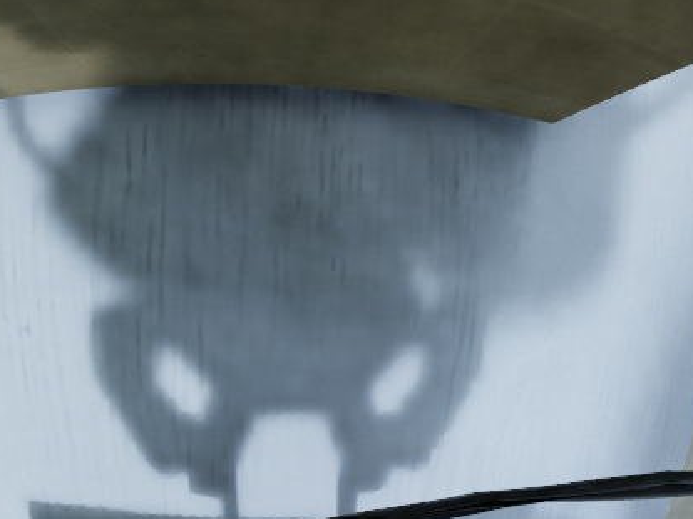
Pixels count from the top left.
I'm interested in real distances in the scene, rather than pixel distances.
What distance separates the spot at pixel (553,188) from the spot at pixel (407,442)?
11.6 centimetres
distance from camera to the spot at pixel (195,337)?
15.4 centimetres
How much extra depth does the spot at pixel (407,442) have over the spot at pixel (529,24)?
7.3 centimetres
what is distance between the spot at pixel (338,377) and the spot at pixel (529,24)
12.8 centimetres
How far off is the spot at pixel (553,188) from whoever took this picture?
17.3 centimetres
